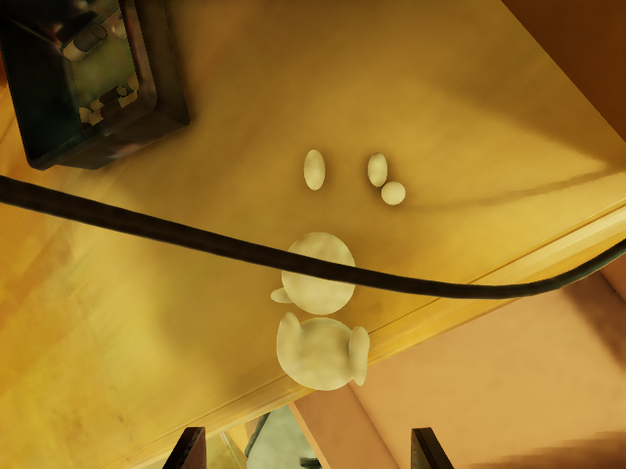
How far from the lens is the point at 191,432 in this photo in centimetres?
10.4

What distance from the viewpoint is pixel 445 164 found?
0.592 ft

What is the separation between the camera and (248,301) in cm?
25.0

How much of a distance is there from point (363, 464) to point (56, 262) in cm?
44.5

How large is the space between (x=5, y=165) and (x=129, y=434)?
389 mm

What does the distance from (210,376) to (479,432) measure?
12.31 inches

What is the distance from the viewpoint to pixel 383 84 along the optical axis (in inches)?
7.51

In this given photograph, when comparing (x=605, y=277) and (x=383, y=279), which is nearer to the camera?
(x=383, y=279)

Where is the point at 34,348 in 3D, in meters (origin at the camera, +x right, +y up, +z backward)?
(-0.389, -0.159, -0.406)

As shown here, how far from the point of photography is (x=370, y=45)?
0.19 m

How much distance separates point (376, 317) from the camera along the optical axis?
0.678 feet

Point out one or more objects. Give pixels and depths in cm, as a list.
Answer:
- small battery (101, 102): 28.3 cm
- toy (310, 365): 14.5 cm
- large battery (78, 49): 28.7 cm

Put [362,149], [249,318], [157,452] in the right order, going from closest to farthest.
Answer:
[362,149] < [249,318] < [157,452]

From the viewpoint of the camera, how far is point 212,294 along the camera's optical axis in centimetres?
26.6

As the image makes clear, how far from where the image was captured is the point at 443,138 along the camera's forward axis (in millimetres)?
180

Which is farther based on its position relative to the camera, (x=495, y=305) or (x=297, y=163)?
(x=297, y=163)

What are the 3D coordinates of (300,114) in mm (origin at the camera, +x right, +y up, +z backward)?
(-9, 89, -216)

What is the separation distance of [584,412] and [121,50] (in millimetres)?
585
